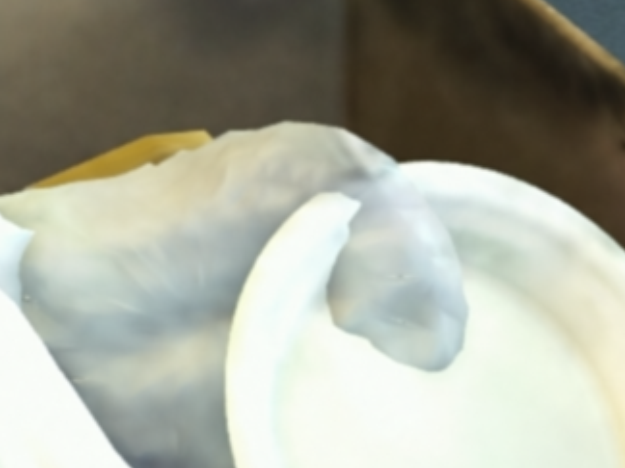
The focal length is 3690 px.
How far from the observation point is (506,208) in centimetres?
110.4

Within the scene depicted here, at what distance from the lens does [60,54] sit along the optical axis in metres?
1.238

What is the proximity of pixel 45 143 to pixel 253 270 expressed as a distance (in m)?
0.225

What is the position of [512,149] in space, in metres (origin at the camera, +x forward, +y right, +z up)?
(1.233, 0.066, 0.028)

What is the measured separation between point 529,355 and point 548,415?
0.019m

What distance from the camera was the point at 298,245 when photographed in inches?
41.54

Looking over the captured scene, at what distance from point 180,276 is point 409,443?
8.2 centimetres

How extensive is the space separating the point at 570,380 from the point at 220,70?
22.5 cm

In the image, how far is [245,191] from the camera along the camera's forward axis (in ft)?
3.503

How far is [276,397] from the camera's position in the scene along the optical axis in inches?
41.42

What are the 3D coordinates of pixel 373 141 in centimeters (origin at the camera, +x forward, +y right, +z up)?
(131.4, 2.2, 3.3)

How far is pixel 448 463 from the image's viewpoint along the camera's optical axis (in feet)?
3.526

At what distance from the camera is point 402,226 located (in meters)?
1.077

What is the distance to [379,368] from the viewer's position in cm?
107.6

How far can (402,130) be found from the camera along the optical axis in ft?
4.242

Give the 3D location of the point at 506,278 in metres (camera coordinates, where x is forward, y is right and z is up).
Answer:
(1.112, 0.058, -0.013)
